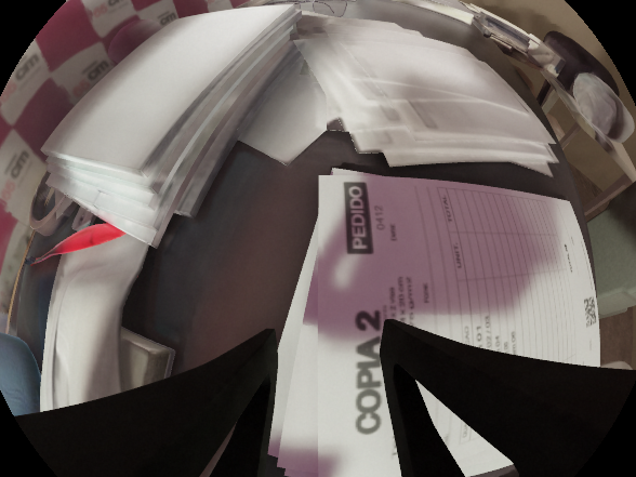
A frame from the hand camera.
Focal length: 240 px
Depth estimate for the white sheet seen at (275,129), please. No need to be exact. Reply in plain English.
The camera is separated from the white sheet seen at (275,129) by 0.13 m.

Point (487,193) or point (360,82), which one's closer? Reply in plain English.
In the comparison between point (360,82) and point (487,193), the closer to the camera is point (487,193).

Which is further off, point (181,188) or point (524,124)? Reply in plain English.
Between point (524,124) and point (181,188), the one that lies farther from the camera is point (524,124).

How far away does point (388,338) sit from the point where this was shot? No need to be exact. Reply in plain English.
The camera's distance to point (388,338) comes out to 0.06 m.

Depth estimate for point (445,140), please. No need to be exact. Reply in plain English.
In camera coordinates, point (445,140) has a depth of 0.13 m.

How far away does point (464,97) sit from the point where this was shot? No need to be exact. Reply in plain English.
Point (464,97) has a depth from the camera of 0.15 m.

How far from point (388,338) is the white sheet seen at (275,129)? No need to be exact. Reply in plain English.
The Euclidean distance from the white sheet seen at (275,129) to point (388,338) measures 0.13 m.

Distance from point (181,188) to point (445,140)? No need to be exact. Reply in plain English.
Measured point to point, point (445,140) and point (181,188) are 0.15 m apart.

